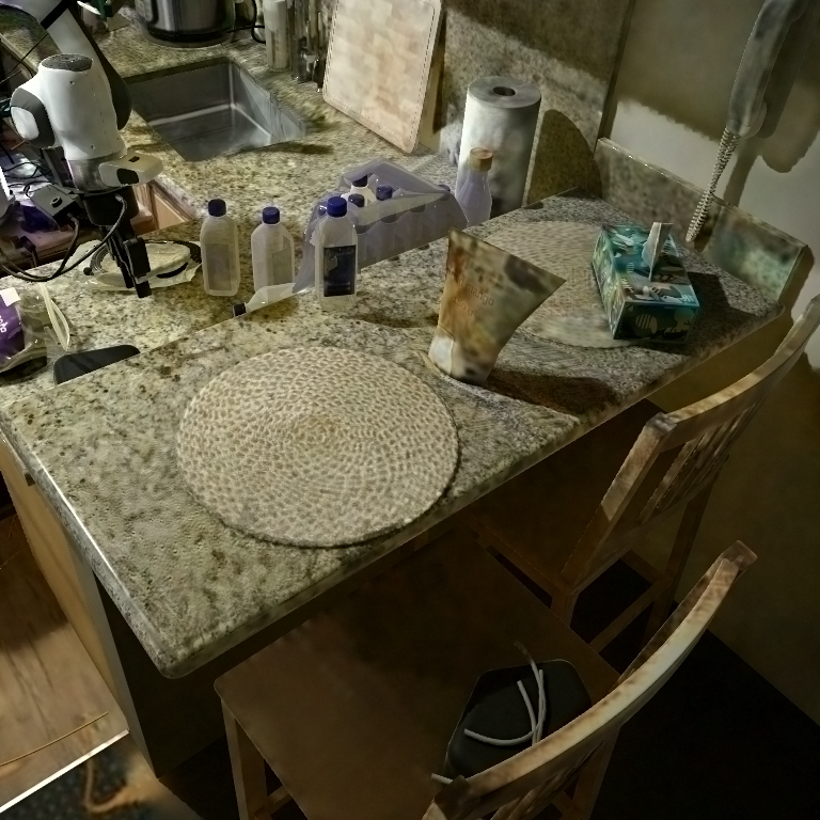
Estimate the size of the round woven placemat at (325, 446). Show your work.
Physical size: about 38.0 cm
Edge pixels: (175, 446), (458, 446)
Size in pixels = 458 - 175 = 283 px
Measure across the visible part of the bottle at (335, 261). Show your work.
Physical size: about 6.7 cm
Edge pixels: (315, 261), (357, 261)
Size in pixels = 357 - 315 = 42 px
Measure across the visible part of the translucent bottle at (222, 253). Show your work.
Physical size: about 6.5 cm
Edge pixels: (201, 255), (238, 253)
Size in pixels = sqrt((238 - 201)^2 + (255 - 253)^2) = 37 px
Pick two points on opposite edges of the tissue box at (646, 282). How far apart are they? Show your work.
Physical size: about 14.1 cm
Edge pixels: (601, 295), (686, 272)
Size in pixels = sqrt((686 - 601)^2 + (295 - 272)^2) = 88 px
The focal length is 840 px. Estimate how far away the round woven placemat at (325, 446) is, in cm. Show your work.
Depth = focal length * physical size / size in pixels = 840 * 38.0 / 283 = 112.8 cm
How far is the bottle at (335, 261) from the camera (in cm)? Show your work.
Depth = focal length * physical size / size in pixels = 840 * 6.7 / 42 = 134.0 cm
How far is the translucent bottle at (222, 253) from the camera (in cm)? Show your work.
Depth = focal length * physical size / size in pixels = 840 * 6.5 / 37 = 147.6 cm
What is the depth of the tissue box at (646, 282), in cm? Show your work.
Depth = focal length * physical size / size in pixels = 840 * 14.1 / 88 = 134.6 cm
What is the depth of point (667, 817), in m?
1.776
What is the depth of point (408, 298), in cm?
140.6
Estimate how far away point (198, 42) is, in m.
2.384
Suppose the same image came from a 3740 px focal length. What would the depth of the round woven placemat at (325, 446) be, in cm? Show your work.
Depth = focal length * physical size / size in pixels = 3740 * 38.0 / 283 = 502.2 cm
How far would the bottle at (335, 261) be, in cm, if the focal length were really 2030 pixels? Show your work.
Depth = focal length * physical size / size in pixels = 2030 * 6.7 / 42 = 323.8 cm
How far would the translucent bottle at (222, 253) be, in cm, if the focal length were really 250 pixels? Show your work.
Depth = focal length * physical size / size in pixels = 250 * 6.5 / 37 = 43.9 cm
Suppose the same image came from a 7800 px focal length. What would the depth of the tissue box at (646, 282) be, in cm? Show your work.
Depth = focal length * physical size / size in pixels = 7800 * 14.1 / 88 = 1249.8 cm
